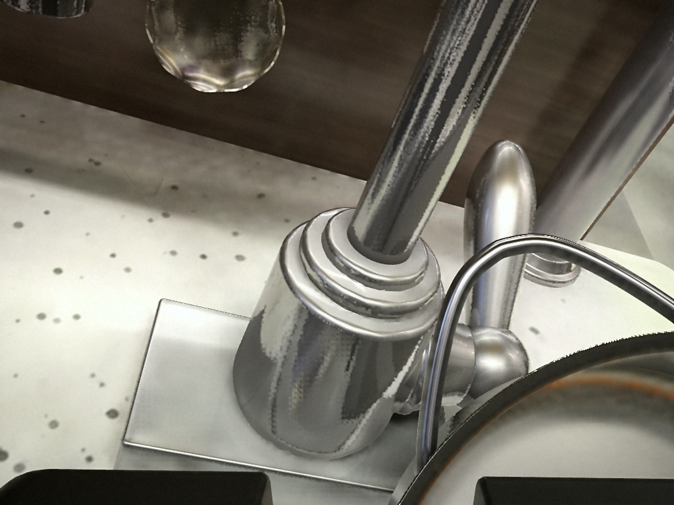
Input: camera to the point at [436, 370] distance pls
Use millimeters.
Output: around 126 mm
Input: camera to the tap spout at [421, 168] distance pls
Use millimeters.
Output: around 138 mm
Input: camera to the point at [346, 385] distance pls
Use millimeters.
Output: around 160 mm
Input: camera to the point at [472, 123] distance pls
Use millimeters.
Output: around 133 mm
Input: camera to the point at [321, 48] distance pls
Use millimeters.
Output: around 267 mm
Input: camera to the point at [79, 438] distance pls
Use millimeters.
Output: around 183 mm
